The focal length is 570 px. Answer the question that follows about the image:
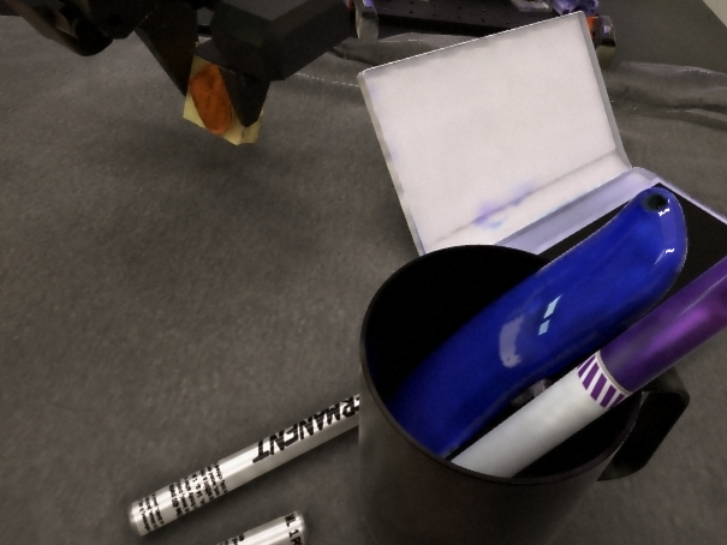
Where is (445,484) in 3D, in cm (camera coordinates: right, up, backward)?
(2.2, -5.3, -15.2)

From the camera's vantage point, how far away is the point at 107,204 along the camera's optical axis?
0.363 m

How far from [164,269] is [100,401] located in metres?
0.079

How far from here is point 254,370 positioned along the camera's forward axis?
0.933 feet

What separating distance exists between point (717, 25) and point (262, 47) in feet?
1.998

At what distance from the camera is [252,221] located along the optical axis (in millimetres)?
350

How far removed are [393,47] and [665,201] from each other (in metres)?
0.370

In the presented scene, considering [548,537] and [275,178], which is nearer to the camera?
[548,537]

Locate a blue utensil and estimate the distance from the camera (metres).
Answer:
[621,256], 0.163 metres

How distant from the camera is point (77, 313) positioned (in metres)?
0.306

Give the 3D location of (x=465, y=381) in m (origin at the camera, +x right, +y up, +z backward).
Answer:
(0.034, -0.035, -0.190)

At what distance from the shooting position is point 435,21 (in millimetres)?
543

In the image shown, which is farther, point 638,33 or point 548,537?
point 638,33

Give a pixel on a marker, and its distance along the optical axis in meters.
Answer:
[266, 450], 0.246 meters

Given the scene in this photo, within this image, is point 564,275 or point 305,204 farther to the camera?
point 305,204

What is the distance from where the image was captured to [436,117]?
1.078ft

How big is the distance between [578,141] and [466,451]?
27.5 centimetres

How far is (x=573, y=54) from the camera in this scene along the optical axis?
1.240 ft

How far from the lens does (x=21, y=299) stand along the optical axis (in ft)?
1.028
